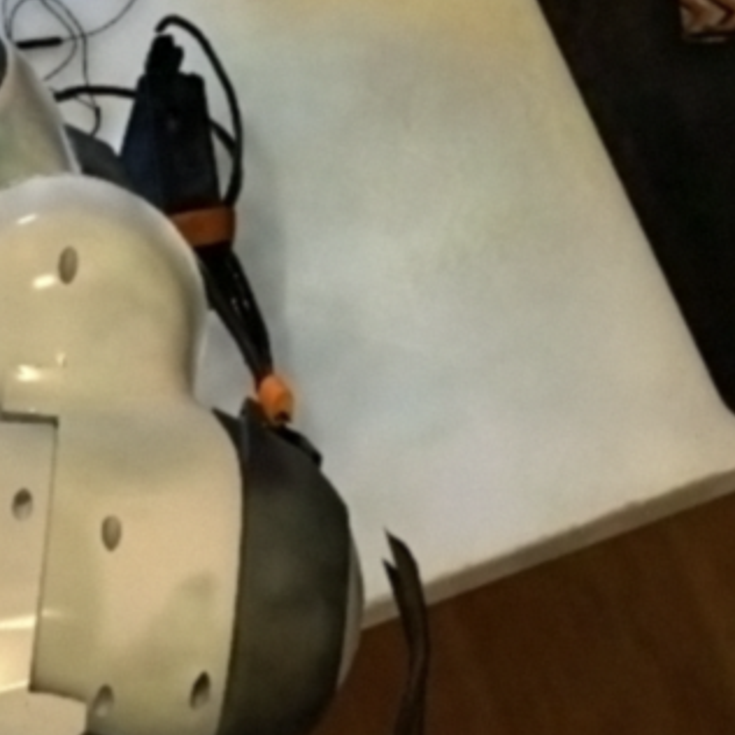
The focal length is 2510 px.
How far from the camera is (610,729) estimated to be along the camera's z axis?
2.152m

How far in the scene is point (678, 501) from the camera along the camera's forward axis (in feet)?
4.801

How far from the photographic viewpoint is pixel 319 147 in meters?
1.568

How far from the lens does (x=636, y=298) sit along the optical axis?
1500 millimetres

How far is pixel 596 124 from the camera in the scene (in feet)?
5.074

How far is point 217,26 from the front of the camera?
161.3 centimetres

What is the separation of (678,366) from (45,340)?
2.226 feet

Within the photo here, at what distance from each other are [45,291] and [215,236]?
1.551 feet

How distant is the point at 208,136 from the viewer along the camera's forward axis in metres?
1.377

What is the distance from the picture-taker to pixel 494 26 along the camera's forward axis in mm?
1587

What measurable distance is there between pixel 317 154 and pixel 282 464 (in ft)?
2.393

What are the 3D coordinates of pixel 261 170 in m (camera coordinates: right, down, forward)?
(-0.066, -0.123, 1.566)

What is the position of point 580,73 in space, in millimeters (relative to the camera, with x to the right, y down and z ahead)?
(133, -184, 1562)

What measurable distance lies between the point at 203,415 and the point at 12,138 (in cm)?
36.0

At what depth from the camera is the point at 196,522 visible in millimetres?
827

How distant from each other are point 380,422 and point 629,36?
11.77 inches

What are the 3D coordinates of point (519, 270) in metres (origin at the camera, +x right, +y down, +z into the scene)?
(0.092, -0.058, 1.517)

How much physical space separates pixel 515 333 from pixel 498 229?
7.1 cm
